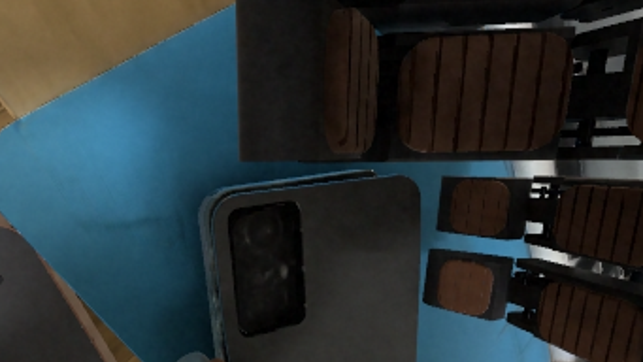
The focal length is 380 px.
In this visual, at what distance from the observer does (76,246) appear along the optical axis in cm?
8.8

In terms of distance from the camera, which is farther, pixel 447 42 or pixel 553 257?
pixel 553 257

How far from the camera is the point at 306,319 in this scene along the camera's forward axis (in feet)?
0.384

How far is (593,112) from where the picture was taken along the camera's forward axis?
0.077 m

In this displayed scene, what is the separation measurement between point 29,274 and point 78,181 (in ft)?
1.636

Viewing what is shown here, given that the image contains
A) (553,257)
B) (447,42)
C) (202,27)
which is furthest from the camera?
(553,257)

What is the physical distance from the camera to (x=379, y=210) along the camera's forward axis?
12.9cm

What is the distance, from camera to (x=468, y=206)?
0.442 ft

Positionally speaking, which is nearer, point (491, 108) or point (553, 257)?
point (491, 108)

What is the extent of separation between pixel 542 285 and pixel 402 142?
91 mm

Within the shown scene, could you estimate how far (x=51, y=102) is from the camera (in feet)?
0.281

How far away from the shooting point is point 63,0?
89mm

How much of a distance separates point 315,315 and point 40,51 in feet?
0.349

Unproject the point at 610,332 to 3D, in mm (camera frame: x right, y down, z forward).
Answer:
(67, 39, 102)

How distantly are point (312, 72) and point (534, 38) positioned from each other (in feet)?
0.131

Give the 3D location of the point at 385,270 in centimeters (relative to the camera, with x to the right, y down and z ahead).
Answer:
(1.9, 3.2, 13.2)

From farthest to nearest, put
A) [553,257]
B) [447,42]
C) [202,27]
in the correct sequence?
[553,257] > [202,27] > [447,42]

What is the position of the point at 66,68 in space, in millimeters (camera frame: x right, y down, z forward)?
(-66, -28, 89)

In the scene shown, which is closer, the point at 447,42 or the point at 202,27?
the point at 447,42

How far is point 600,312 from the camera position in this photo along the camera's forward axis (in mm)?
105

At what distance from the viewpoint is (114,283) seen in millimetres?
95

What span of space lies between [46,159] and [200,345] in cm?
7.3

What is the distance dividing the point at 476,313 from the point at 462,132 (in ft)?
0.278
